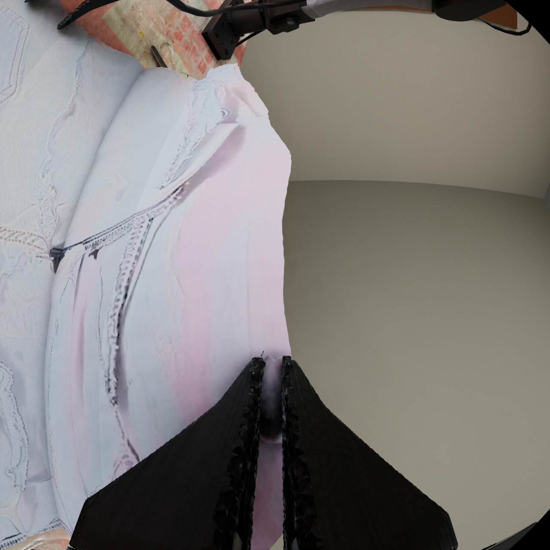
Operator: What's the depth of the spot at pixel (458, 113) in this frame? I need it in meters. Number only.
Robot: 1.282
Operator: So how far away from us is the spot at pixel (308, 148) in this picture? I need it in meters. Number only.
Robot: 1.837
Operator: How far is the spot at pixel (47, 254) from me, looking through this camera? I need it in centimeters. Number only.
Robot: 15.2
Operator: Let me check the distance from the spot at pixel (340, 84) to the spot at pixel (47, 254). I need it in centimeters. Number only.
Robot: 181.3
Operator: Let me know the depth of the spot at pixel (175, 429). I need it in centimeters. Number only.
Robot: 10.0
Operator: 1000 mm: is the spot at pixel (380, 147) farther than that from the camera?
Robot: yes
